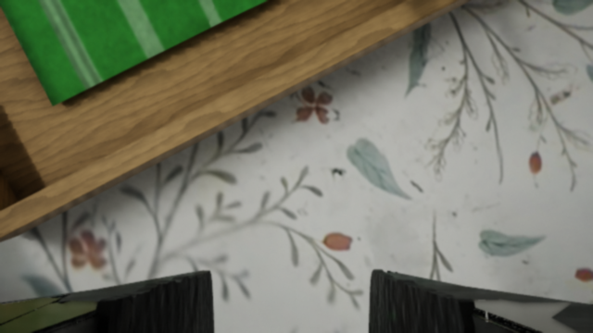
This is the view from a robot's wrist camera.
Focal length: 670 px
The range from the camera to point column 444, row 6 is 228 mm.
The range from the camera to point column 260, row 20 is 260 mm.
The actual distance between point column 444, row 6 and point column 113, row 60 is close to 121 mm.
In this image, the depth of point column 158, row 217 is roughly 265 mm.
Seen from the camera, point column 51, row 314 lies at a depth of 48 mm.
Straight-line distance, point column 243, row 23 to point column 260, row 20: 7 mm.
